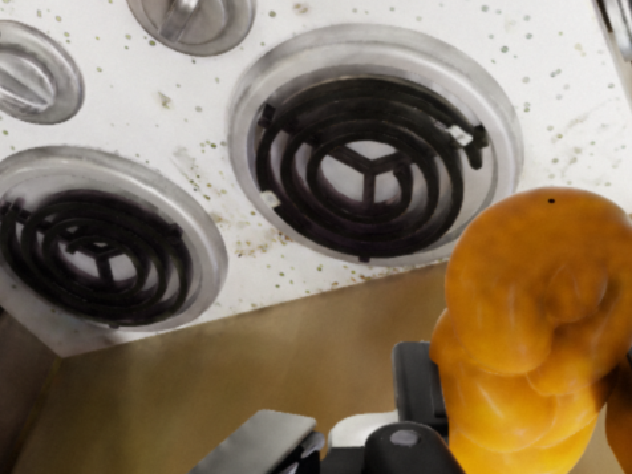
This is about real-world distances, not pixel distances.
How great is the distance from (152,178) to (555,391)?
303 millimetres

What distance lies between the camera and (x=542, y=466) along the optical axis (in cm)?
16.8

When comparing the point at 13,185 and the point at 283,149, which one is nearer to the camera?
the point at 283,149

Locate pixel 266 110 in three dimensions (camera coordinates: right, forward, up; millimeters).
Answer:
(-21, 363, 54)

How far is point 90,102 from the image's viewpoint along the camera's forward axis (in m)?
0.396

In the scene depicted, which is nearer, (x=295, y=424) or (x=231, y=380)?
(x=295, y=424)

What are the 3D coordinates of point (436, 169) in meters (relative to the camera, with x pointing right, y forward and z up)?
(0.053, 0.371, 0.030)

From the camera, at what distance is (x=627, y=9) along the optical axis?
13.70 inches

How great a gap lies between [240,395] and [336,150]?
148mm

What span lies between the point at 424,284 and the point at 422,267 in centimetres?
1.3

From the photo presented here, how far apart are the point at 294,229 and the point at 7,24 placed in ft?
0.508

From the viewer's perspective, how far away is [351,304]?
1.462 feet

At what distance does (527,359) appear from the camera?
14.0cm

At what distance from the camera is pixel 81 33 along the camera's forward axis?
0.370 metres

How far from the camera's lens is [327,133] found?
368 millimetres

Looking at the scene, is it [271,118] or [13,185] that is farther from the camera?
[13,185]

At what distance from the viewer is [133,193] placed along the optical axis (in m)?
0.420

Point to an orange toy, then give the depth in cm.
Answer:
(526, 349), 13.8 cm
